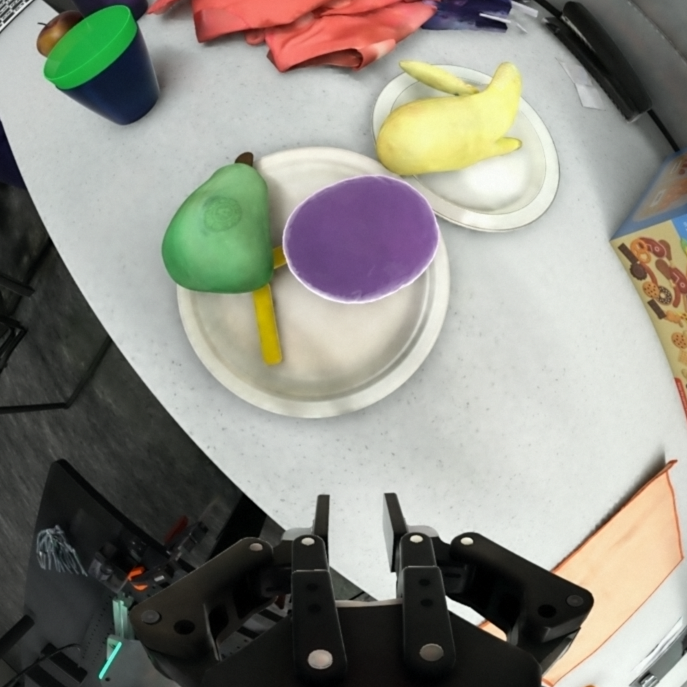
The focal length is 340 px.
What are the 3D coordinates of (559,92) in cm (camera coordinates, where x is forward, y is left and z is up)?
(23.1, -22.4, 25.8)

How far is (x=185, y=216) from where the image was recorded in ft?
0.49

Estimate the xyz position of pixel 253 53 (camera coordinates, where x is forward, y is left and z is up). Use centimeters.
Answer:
(21.8, 8.0, 26.0)

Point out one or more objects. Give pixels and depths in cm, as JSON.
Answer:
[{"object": "green toy pear", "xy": [196, 241], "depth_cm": 14.8}, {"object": "yellow plush banana", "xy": [455, 118], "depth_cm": 16.5}, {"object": "dark blue cup", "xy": [136, 83], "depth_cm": 17.1}, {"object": "purple toy", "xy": [373, 226], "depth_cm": 15.9}, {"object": "black stapler", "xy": [617, 75], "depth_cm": 20.6}, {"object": "yellow fry", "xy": [270, 343], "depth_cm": 20.9}]

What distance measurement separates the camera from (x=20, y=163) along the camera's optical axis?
0.21 metres

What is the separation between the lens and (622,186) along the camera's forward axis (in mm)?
235

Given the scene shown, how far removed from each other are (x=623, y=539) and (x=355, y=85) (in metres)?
0.52

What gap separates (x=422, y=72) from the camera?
0.539 feet

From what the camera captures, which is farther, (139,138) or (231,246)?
(139,138)

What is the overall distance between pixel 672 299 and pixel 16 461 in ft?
7.06

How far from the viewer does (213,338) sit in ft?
0.68

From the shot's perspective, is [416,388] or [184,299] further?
[416,388]

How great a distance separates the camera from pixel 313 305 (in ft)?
0.72

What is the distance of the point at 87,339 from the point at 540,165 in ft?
4.68

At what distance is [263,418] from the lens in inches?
8.74

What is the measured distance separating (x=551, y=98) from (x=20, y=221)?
194.9 centimetres

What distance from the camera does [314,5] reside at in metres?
0.17

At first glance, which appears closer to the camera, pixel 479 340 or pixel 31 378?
pixel 479 340
